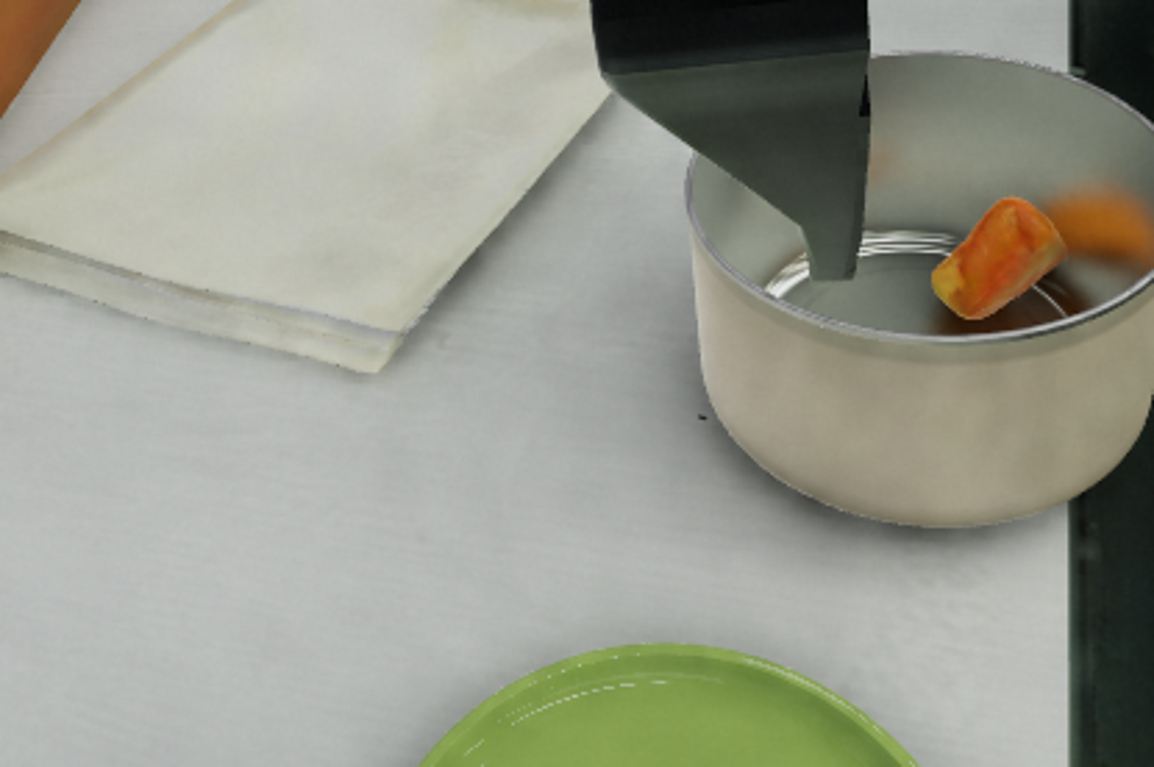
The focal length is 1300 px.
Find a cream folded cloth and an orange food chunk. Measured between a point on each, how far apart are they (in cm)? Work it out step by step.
Cream folded cloth: pixel (335, 134), depth ~ 47.8 cm
Orange food chunk: pixel (1019, 254), depth ~ 33.5 cm
Offset across the image ~ 19.5 cm
Depth offset = 47.8 - 33.5 = 14.3 cm
Total distance = sqrt(offset across the image**2 + depth offset**2) = sqrt(19.5**2 + 14.3**2) = 24.2 cm
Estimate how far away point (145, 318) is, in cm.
42.6
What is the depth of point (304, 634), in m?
0.32
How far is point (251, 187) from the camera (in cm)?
46.1
